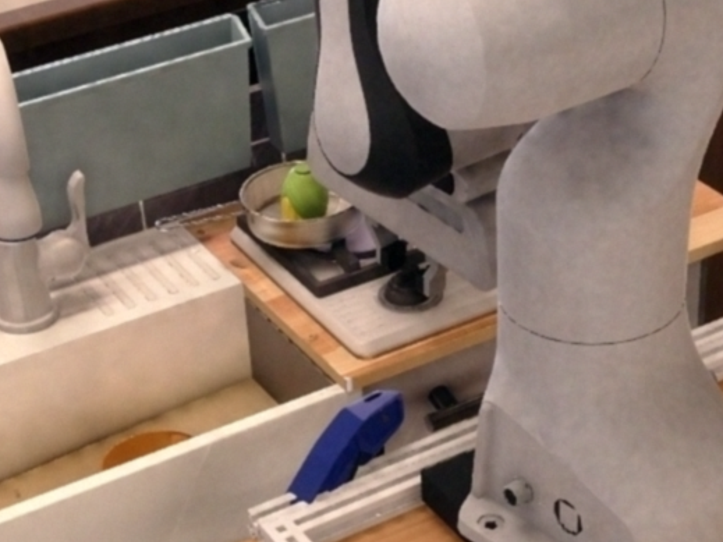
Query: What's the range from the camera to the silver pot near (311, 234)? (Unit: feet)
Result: 4.7 feet
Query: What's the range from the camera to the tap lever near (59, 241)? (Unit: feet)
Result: 4.7 feet
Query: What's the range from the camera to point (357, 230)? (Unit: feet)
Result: 4.9 feet
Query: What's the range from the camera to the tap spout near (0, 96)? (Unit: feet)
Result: 4.1 feet
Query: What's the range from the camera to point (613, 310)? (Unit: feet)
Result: 3.5 feet
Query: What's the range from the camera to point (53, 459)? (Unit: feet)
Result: 4.8 feet
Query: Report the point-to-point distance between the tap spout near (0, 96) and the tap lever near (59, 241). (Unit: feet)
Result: 0.7 feet
